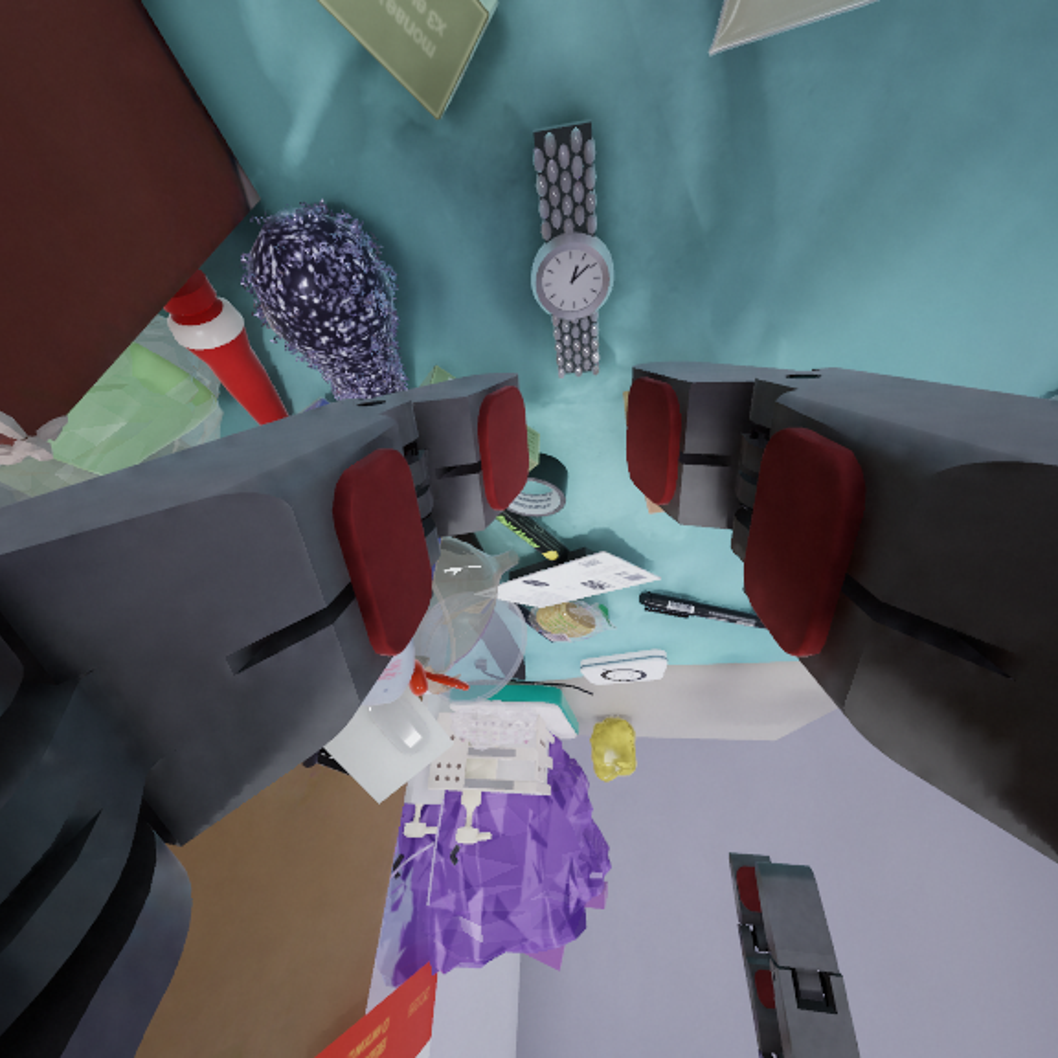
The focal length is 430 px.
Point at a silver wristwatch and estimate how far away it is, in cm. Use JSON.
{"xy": [564, 179], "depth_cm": 11.7}
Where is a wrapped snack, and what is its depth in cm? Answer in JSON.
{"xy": [579, 623], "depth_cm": 35.2}
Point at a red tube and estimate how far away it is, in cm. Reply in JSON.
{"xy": [188, 309], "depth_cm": 14.1}
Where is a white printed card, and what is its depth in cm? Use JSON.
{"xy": [616, 572], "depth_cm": 28.1}
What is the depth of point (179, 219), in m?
0.104
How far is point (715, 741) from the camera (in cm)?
155.9
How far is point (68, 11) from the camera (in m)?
0.085
